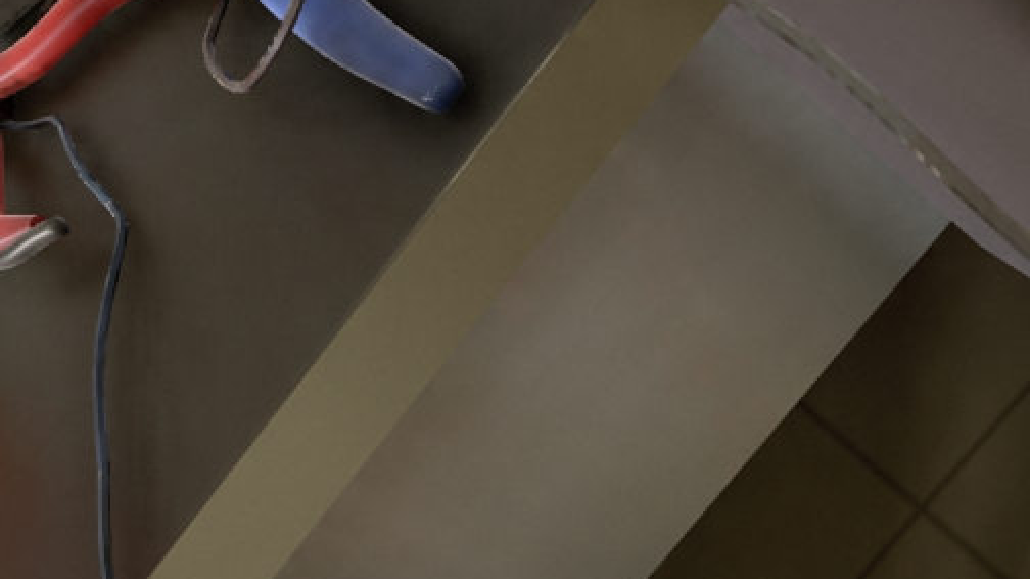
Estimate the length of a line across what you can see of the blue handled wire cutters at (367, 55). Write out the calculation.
Physical span ≈ 1.1 cm
Edges: (353, 73), (393, 22)
Span in pixels = √((393 − 353)² + (73 − 22)²) = 65 px
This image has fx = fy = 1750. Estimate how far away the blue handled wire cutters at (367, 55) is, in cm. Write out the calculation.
Depth = focal length × physical span / span in pixels = 1750 × 1.1 / 65 = 29.6 cm
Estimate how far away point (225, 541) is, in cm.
30.9
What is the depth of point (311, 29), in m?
0.329
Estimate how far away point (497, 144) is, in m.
0.290
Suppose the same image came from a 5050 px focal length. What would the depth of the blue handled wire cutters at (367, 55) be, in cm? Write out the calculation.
Depth = focal length × physical span / span in pixels = 5050 × 1.1 / 65 = 85.5 cm
